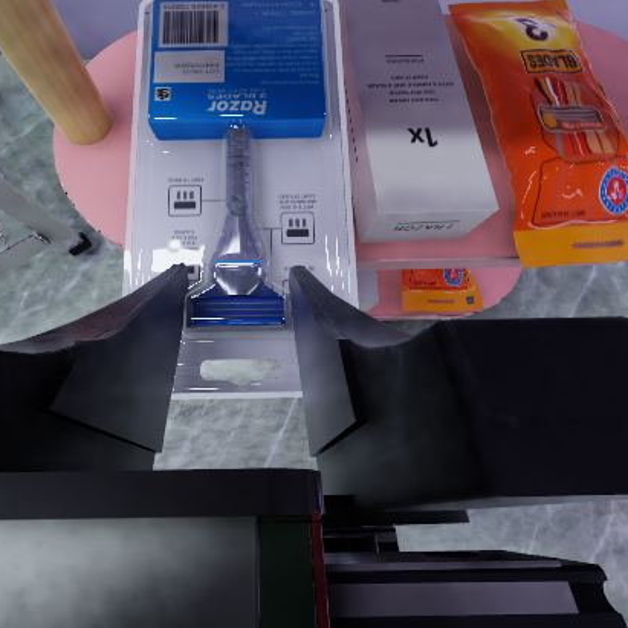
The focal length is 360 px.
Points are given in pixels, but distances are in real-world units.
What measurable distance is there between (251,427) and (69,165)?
10.53 inches

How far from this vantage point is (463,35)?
0.744ft

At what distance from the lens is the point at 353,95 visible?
18.3 cm

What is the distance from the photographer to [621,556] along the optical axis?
39.4cm

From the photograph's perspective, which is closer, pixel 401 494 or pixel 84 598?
pixel 84 598

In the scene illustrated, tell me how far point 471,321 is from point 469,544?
1.313 feet

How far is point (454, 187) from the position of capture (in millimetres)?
173

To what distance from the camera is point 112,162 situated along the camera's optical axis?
0.597ft

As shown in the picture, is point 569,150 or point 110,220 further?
point 569,150

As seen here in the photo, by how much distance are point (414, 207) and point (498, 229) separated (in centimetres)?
7.1

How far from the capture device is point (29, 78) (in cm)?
13.4

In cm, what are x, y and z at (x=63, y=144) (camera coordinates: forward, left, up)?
(17.9, 14.8, 10.2)

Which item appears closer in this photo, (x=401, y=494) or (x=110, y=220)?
(x=401, y=494)

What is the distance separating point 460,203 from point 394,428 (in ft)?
0.489

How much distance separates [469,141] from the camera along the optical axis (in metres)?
0.180

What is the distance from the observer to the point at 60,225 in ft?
0.982

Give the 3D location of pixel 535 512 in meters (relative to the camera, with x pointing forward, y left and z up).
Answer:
(0.388, -0.186, -0.165)

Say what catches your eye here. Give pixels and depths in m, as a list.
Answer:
- orange razor pack (585, 168): 0.202 m
